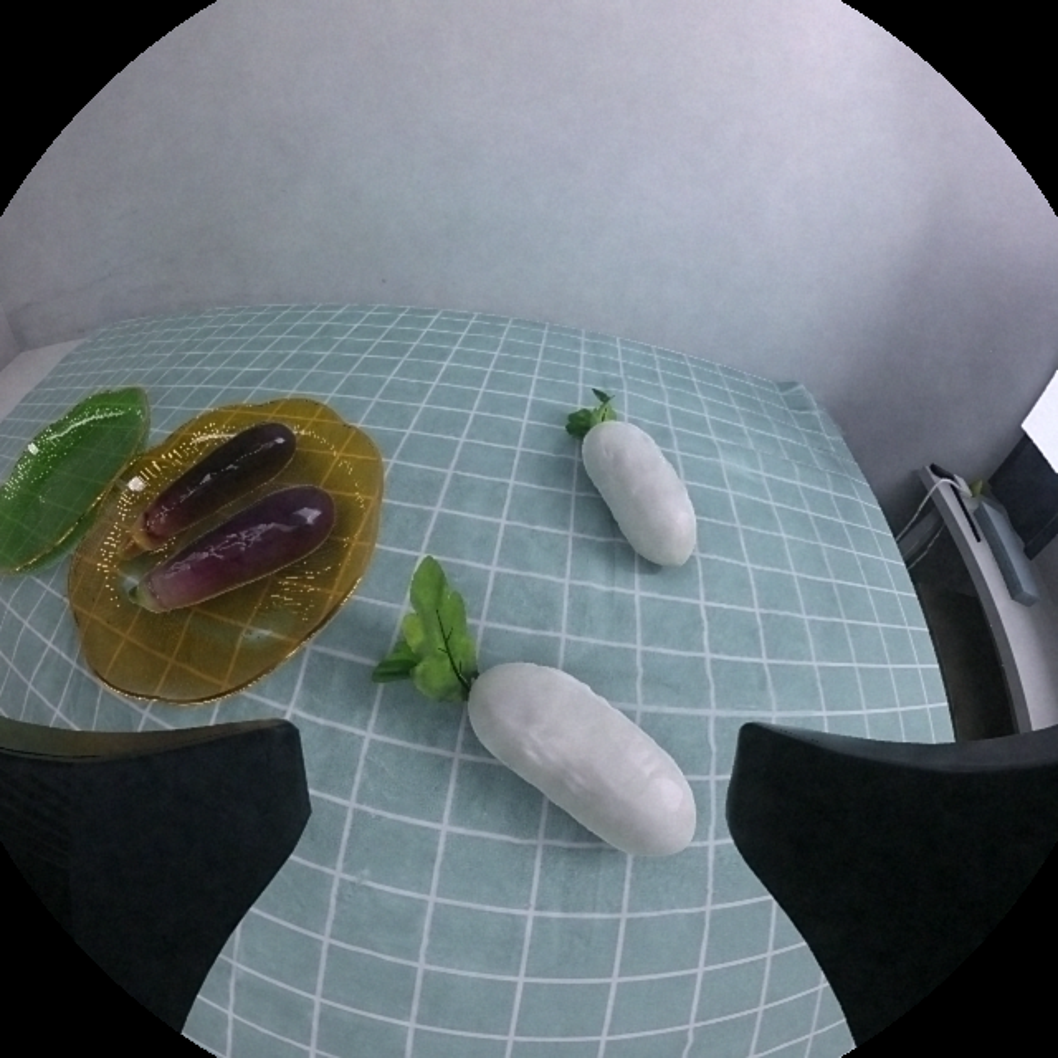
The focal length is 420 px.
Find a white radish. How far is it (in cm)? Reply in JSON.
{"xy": [653, 528], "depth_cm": 25.7}
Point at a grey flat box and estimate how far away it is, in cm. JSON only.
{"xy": [991, 518], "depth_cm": 43.6}
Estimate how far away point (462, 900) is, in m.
0.145
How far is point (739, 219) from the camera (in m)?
0.363
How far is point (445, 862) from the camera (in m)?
0.157
